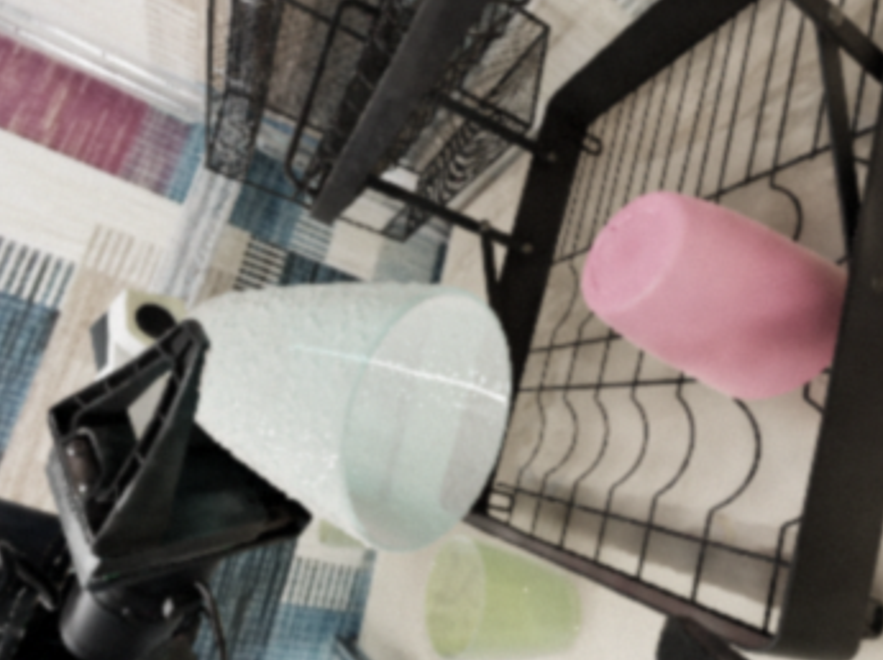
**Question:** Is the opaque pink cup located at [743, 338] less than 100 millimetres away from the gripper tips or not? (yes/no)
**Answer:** no

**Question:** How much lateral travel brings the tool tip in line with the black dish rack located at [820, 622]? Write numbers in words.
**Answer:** right by one hundred forty-eight millimetres

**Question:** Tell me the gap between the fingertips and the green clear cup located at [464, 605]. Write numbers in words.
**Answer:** three hundred ten millimetres

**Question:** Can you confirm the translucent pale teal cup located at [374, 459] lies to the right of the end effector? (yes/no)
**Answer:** no

